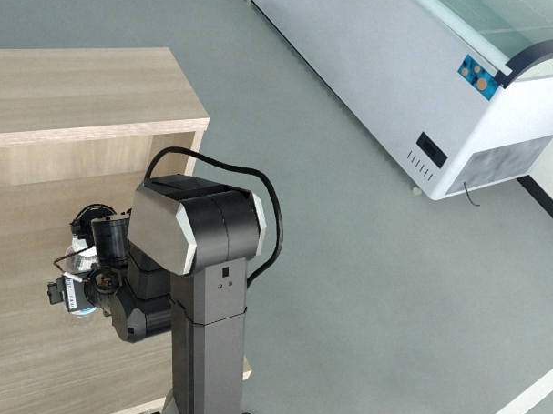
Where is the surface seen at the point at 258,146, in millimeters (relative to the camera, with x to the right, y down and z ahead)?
(-77, -255, 2648)

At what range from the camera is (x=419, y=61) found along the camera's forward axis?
2.552m

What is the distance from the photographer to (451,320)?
2.272 m

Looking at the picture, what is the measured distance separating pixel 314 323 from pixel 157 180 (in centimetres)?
158.4

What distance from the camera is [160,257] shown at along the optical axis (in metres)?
0.523

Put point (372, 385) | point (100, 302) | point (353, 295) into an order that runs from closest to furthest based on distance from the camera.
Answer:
point (100, 302) < point (372, 385) < point (353, 295)

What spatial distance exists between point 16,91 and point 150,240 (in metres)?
0.518

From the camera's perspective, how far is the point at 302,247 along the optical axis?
230.7cm

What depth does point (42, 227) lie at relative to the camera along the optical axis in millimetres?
1101

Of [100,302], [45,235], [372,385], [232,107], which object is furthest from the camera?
[232,107]

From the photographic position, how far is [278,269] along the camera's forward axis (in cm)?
219.7

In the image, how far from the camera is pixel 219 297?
523 mm

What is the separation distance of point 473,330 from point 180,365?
1.913m

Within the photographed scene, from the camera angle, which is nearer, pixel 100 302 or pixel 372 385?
pixel 100 302

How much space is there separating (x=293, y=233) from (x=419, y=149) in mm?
705

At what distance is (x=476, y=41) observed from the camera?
2.325 metres

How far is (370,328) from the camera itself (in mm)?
2134

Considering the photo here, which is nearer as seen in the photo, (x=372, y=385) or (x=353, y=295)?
(x=372, y=385)

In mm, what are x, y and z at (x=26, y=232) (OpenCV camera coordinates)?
(-436, 45, 1083)

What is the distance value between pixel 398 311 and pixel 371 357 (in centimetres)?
24.9

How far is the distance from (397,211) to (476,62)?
671 mm

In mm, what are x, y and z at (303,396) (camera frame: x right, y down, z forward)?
(83, 576, 1870)
